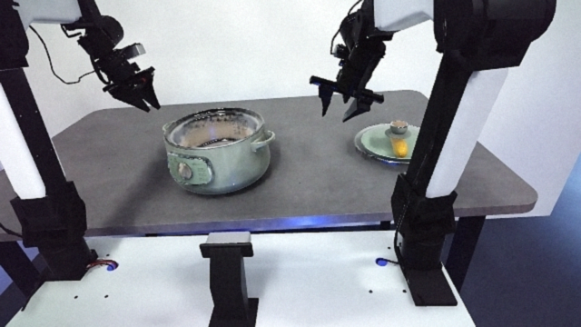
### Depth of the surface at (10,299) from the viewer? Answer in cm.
140.7 cm

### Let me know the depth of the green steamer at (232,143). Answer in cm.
64.6 cm

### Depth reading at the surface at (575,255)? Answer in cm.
141.4 cm

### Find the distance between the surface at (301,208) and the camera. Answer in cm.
65.7 cm

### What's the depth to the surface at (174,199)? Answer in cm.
71.5 cm

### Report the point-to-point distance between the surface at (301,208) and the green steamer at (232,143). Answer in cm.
20.2 cm

